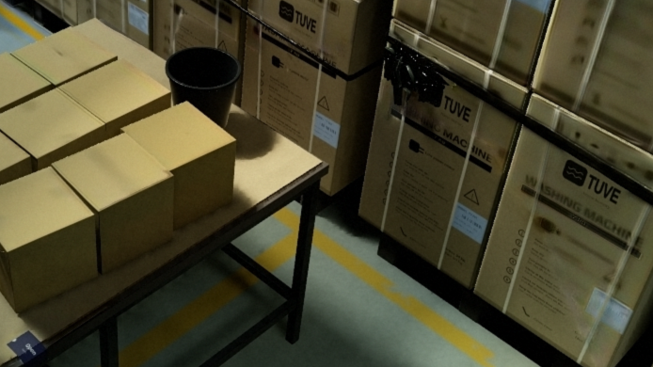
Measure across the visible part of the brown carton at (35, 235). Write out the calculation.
True size: about 35.2 cm
Endpoints: (10, 181), (62, 293)
Apparent size = sqrt((62 - 10)^2 + (293 - 181)^2) = 123 px
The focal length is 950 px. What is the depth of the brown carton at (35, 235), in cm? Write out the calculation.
Distance = focal length * true size / apparent size = 950 * 35.2 / 123 = 271.9 cm
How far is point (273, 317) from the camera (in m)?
3.580
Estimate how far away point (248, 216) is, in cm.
305.6
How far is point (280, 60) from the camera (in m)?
4.079
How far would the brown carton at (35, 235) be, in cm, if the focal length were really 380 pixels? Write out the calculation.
Distance = focal length * true size / apparent size = 380 * 35.2 / 123 = 108.7 cm
